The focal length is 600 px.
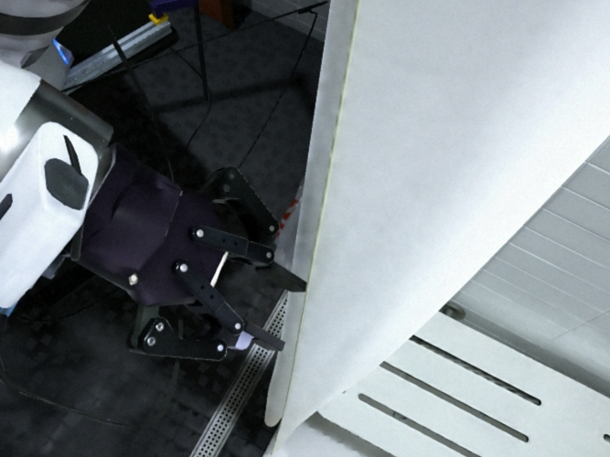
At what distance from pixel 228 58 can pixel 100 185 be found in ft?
6.716

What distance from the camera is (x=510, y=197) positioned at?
231 mm

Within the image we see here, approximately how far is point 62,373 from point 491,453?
123.2cm

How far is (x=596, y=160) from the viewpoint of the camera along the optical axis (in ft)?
2.603

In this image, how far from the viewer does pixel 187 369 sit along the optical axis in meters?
1.817

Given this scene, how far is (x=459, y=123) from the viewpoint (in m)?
0.195

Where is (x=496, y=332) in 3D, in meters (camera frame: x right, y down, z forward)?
(0.469, 0.255, 1.453)

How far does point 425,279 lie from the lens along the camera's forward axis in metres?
0.321

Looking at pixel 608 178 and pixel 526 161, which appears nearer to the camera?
pixel 526 161

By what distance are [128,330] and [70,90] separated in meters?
0.960

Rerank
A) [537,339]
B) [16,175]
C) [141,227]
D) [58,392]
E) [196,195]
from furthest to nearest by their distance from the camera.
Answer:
[58,392] → [537,339] → [196,195] → [141,227] → [16,175]

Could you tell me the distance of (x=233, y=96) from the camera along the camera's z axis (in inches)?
87.18

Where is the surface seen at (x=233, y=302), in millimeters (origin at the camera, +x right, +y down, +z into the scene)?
(-226, 237, 1906)

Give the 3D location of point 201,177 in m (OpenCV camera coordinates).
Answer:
(-0.357, -0.175, 2.075)

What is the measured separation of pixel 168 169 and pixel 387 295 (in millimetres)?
211

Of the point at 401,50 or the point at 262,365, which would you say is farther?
the point at 262,365

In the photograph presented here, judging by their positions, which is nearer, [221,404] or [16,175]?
[16,175]

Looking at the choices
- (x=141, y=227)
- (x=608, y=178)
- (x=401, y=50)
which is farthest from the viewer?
(x=608, y=178)

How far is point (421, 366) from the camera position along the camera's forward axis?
137.7 cm

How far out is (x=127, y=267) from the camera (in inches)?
13.95

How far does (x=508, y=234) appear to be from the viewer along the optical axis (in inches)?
10.91

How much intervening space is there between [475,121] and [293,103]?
2073 mm

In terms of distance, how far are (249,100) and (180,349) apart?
191.9 cm
